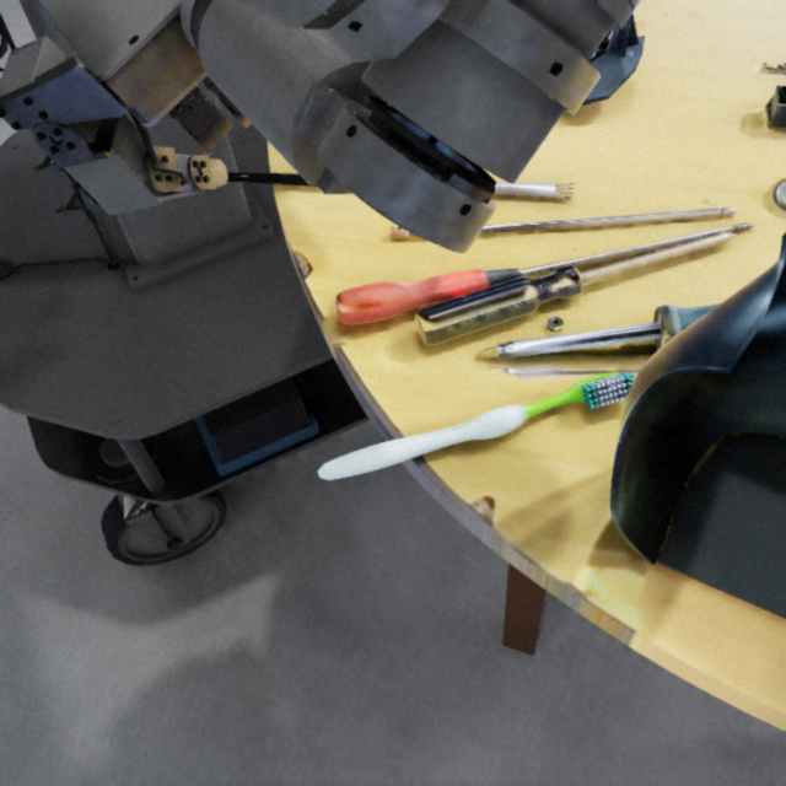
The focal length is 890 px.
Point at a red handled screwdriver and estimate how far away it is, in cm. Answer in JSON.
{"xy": [387, 306], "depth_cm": 48.3}
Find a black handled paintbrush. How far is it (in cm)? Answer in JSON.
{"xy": [552, 187], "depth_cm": 53.8}
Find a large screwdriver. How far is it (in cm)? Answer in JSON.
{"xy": [673, 319], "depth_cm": 44.9}
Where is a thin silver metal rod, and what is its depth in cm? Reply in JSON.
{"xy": [714, 211], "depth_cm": 51.9}
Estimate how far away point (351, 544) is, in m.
1.291
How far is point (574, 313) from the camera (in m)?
0.490
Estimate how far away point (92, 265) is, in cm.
105.8
